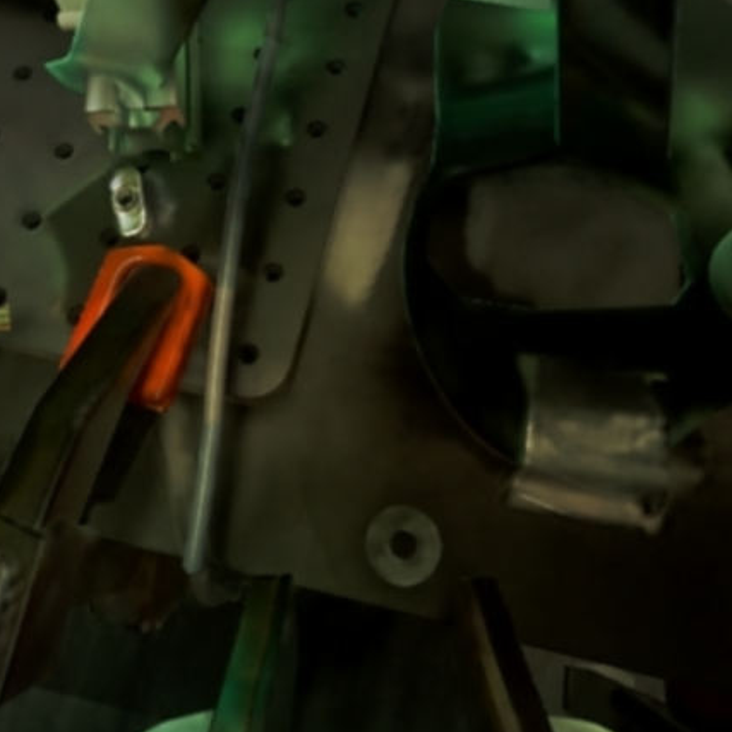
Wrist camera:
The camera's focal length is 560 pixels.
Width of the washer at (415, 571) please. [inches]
roughly 0.8 in

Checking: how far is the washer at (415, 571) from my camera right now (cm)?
Roughly 14.6 cm from the viewpoint.

